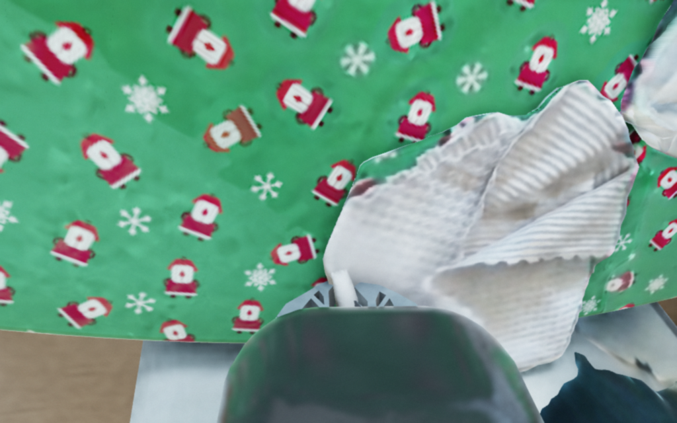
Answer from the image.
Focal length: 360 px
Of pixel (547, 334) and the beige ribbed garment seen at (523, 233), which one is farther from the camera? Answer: That's pixel (547, 334).
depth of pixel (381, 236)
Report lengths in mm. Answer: I'd estimate 168 millimeters.
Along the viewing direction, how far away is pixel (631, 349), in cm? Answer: The camera is 26.5 centimeters from pixel (631, 349).
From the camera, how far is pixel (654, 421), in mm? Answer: 217 millimeters from the camera.
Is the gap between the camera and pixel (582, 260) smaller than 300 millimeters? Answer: Yes
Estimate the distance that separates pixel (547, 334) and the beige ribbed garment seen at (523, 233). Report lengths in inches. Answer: Looks like 3.3 inches.
